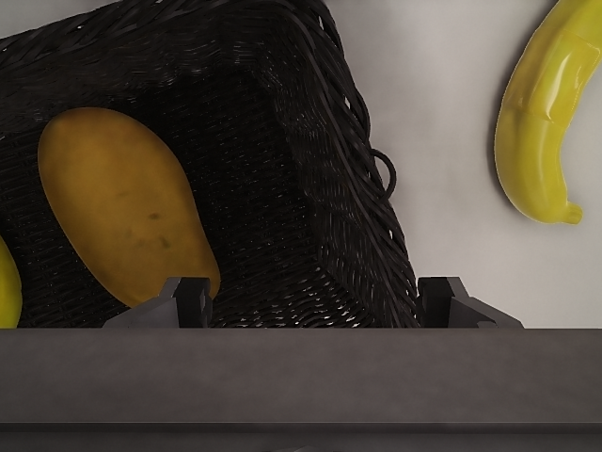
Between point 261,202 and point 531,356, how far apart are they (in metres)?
0.195

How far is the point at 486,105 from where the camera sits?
12.23 inches

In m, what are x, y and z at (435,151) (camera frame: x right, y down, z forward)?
(0.080, -0.044, 0.316)

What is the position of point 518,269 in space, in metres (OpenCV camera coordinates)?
(0.139, 0.028, 0.340)

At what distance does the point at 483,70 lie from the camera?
30.5 centimetres

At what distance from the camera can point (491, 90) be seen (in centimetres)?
30.8

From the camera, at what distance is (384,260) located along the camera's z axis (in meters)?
0.229

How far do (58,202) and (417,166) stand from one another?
0.194 m

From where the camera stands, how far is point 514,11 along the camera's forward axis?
0.297 m

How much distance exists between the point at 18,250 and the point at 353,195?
7.83 inches

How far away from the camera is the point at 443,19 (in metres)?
0.296

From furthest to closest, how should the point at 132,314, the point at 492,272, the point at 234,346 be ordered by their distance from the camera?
the point at 492,272
the point at 132,314
the point at 234,346

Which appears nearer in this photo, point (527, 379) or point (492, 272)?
point (527, 379)

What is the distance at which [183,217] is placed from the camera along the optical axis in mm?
267

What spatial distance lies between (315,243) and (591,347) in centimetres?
19.0

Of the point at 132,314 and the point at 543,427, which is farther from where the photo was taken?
the point at 132,314

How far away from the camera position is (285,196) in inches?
12.02

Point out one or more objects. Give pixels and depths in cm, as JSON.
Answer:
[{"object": "yellow banana", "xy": [528, 95], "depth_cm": 28.2}, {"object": "orange-yellow mango", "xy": [102, 155], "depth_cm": 24.4}]
